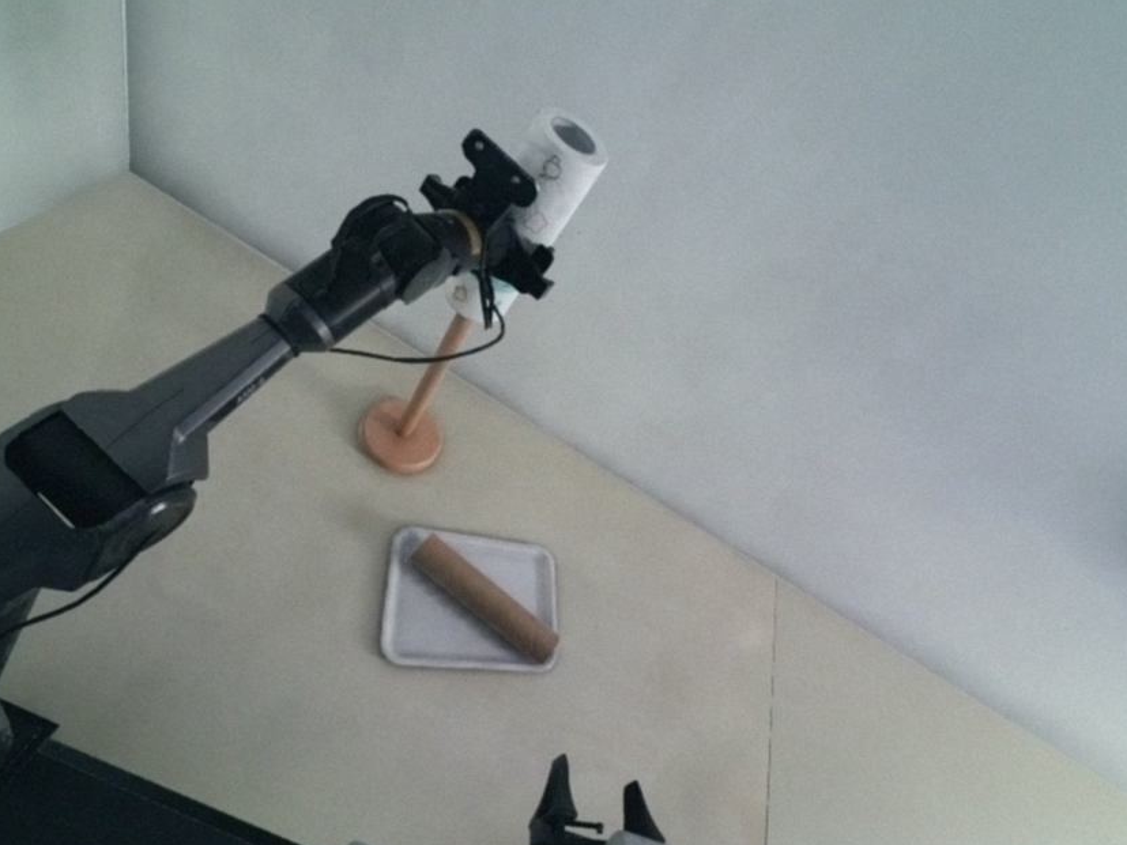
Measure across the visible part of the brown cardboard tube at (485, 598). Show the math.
Real span ≈ 24.3 cm
Opposite edges: (420, 545), (552, 653)
Span in pixels = √((552 − 420)² + (653 − 545)²) = 171 px
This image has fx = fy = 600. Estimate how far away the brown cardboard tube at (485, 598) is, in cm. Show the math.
Distance = focal length × real span ÷ span in pixels = 600 × 24.3 ÷ 171 = 85.3 cm
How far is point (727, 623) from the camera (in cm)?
113.0
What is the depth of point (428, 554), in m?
0.85
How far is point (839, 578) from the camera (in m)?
1.22
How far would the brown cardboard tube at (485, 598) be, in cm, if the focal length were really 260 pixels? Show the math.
Distance = focal length × real span ÷ span in pixels = 260 × 24.3 ÷ 171 = 36.9 cm
